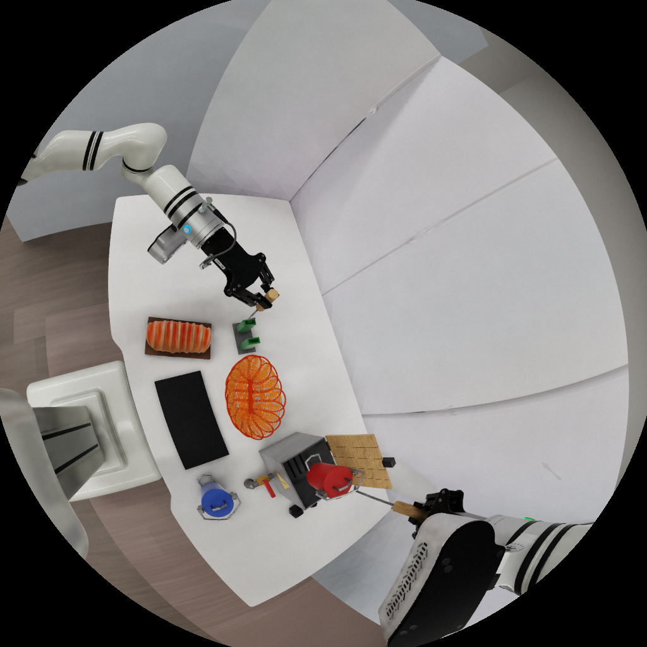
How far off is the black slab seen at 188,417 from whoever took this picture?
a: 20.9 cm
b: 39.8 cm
b
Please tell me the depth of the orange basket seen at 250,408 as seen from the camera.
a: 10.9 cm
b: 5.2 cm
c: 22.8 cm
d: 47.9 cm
d
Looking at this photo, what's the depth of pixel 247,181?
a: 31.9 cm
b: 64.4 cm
b
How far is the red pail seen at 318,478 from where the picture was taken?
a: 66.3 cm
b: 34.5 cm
b
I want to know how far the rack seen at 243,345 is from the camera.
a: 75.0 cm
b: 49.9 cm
b
